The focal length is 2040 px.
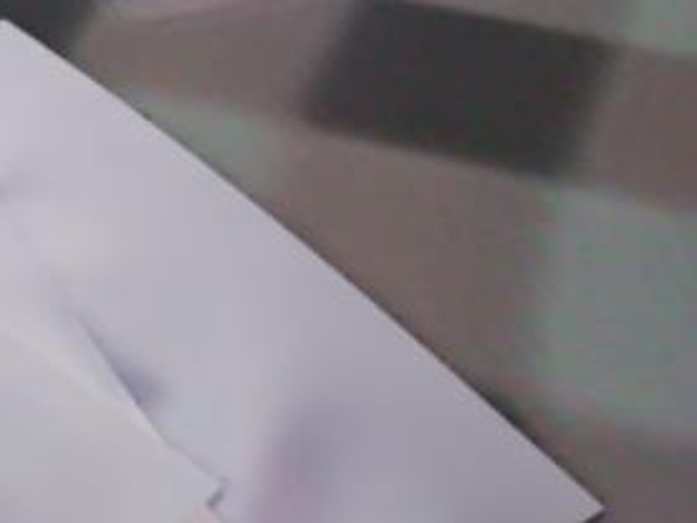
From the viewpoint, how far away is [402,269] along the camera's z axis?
71.7 cm

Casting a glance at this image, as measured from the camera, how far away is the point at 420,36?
32.62 inches

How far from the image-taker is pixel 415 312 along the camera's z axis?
70.3 cm

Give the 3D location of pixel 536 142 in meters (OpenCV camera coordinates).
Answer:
(0.071, -0.045, 0.778)

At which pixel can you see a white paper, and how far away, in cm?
(253, 322), 69.1 cm

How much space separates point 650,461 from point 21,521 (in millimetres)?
203

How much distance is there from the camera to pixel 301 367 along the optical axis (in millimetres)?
680

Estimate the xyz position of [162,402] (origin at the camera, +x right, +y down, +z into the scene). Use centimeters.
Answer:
(-6.1, 4.7, 66.8)

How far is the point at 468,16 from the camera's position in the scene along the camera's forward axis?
2.766 feet

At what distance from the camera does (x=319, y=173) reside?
29.53 inches

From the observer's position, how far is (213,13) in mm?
830

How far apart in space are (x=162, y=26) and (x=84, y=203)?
0.12 m

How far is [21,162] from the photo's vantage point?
2.423ft

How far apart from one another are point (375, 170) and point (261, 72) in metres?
0.07

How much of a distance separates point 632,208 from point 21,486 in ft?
0.82
